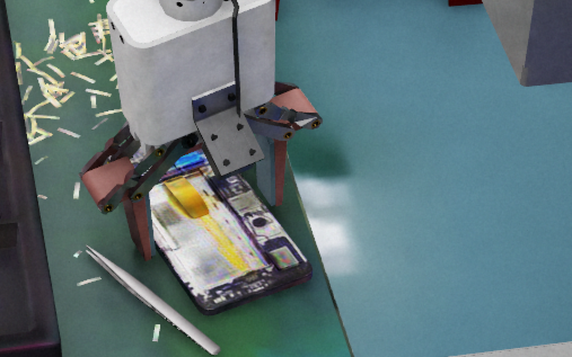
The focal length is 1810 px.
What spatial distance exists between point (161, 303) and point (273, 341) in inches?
2.74

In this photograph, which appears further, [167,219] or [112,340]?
[167,219]

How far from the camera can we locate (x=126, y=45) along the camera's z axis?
941 mm

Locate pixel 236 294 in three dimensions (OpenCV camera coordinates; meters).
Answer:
(-0.029, 0.068, 1.061)

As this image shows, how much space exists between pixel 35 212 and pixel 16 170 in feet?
0.132

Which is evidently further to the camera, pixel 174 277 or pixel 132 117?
pixel 174 277

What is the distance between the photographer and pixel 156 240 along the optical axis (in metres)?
1.093

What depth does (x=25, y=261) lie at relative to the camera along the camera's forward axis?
1.047 m

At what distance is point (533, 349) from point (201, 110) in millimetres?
581

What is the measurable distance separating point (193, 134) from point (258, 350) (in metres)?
0.131

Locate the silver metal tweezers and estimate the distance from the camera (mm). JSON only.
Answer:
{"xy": [139, 288], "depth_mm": 1062}

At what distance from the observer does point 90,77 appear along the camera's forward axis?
3.998 feet

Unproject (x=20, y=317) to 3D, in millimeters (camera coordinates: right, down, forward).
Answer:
(-152, 80, 1038)

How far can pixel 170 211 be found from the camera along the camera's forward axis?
3.661 feet

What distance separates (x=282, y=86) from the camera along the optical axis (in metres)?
1.068

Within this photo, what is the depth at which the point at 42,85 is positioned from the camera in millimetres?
1205

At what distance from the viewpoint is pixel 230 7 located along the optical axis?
954 mm

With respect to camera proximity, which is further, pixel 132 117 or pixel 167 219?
pixel 167 219

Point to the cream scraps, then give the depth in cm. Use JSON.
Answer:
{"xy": [50, 48], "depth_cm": 123.7}
